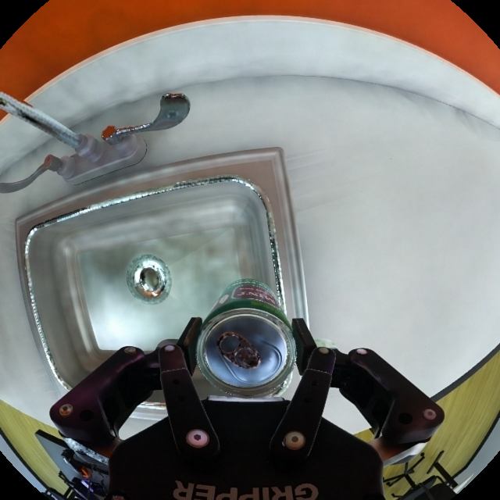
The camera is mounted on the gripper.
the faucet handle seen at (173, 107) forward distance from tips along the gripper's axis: 1.5 inches
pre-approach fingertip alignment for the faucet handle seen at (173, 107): 2.5 inches left; 6.8 inches up
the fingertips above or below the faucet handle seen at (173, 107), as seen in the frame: below
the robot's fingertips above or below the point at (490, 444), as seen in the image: above
